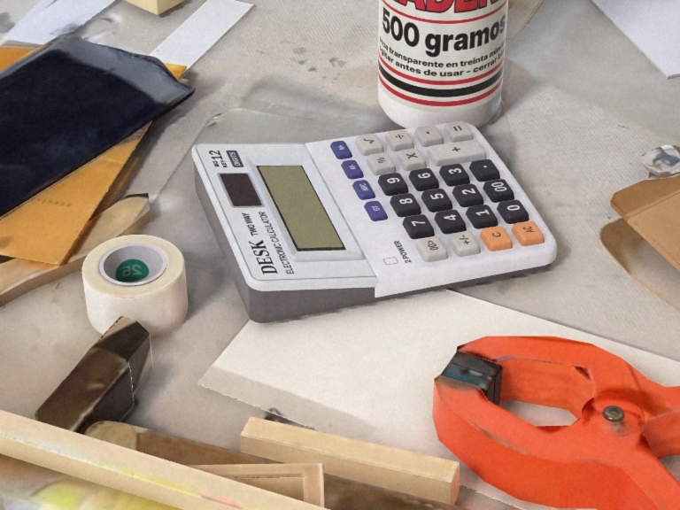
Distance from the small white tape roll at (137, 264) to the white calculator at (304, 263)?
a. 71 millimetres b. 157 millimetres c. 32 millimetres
a

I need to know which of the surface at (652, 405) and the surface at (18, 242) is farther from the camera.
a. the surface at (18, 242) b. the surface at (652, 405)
a

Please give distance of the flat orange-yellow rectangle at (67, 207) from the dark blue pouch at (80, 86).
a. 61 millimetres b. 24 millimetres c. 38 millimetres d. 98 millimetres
d

